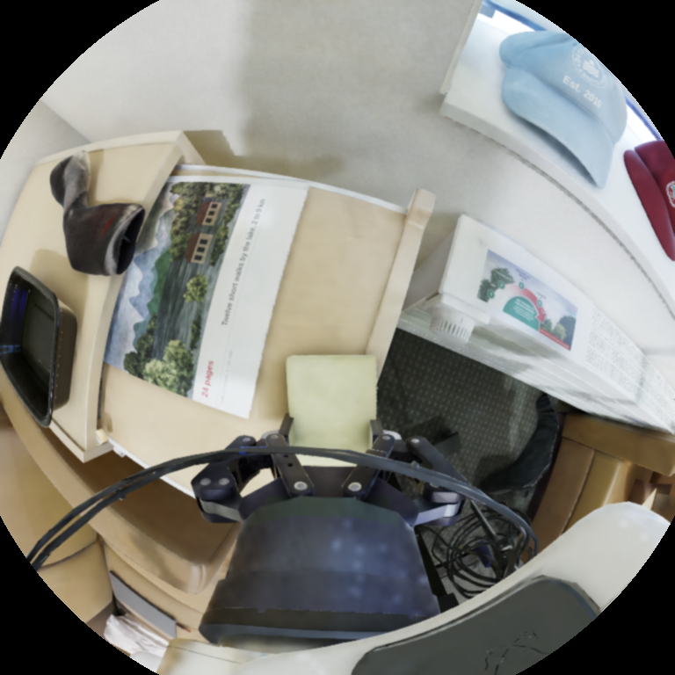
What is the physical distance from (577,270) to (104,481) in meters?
0.815

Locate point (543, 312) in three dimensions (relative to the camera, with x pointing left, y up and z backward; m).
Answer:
(-0.307, 0.037, -0.307)

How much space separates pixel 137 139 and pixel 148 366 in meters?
0.278

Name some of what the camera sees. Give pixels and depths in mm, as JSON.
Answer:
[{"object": "light blue cap", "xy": [520, 104], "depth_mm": 128}, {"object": "black plastic tray", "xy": [53, 330], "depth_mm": 184}]

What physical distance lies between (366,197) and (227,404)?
0.229m

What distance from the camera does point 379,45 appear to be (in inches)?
4.66

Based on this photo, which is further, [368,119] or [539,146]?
[368,119]

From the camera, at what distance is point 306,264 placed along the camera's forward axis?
0.222 meters

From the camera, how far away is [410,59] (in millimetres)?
125

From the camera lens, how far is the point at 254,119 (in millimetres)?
259

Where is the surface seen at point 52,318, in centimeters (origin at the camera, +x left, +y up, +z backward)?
(35.1, 2.3, -18.5)

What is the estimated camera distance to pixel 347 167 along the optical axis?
1.069ft

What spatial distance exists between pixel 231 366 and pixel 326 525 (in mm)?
180

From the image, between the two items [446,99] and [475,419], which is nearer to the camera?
[446,99]

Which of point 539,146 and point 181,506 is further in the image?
point 181,506

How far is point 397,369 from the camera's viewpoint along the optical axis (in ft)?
3.011

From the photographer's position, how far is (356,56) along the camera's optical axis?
13.7 cm

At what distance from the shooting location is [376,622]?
0.032 metres
